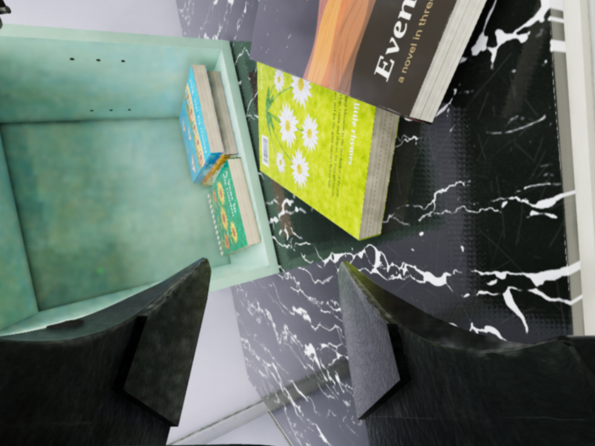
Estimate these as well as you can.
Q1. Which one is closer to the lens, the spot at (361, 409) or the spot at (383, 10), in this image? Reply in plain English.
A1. That's the spot at (361, 409).

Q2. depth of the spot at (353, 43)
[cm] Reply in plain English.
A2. 17.7 cm from the camera.

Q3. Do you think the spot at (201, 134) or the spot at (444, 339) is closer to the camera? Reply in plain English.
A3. The spot at (444, 339), I think.

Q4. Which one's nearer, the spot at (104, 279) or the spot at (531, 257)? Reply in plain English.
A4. The spot at (531, 257).

